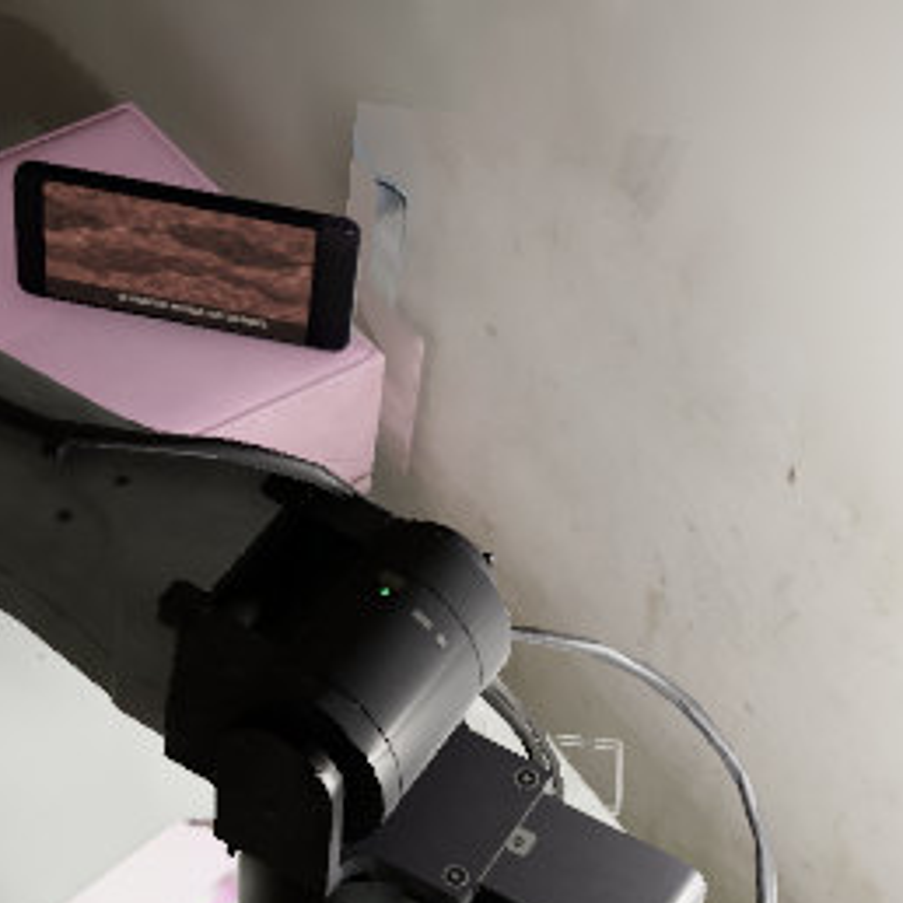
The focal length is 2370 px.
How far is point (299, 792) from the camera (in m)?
0.589
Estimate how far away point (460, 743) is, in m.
0.638
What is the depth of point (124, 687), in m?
0.615
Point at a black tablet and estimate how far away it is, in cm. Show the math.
Pixel: (131, 246)
Edges: (14, 223), (356, 287)
Apparent size = sqrt((356 - 14)**2 + (287 - 223)**2) = 348 px
Actual size ~ 16.3 cm
Distance from the camera = focal length * actual size / apparent size = 2370 * 16.3 / 348 = 111.0 cm
